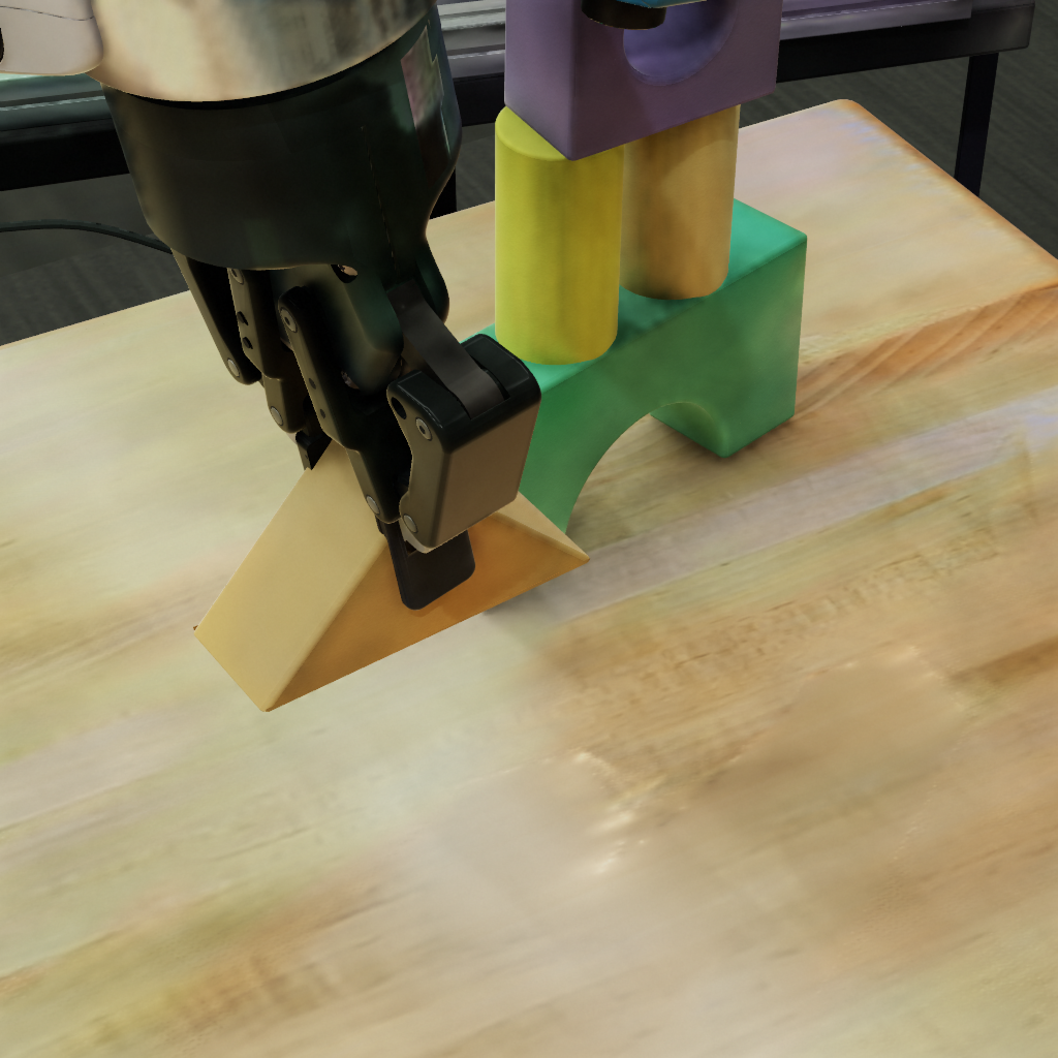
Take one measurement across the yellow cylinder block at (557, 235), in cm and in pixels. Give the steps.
Physical size ≈ 3.8 cm
Edges: (495, 235), (620, 235)
Size in pixels = 620 − 495 = 125 px
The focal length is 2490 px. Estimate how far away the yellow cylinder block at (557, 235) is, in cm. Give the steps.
Distance from the camera = focal length × physical size / size in pixels = 2490 × 3.8 / 125 = 75.7 cm
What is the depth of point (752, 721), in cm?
75.2
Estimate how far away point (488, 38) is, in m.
1.25
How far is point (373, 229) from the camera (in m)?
0.54
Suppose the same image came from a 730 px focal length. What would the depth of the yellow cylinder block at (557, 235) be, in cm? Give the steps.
Distance from the camera = focal length × physical size / size in pixels = 730 × 3.8 / 125 = 22.2 cm
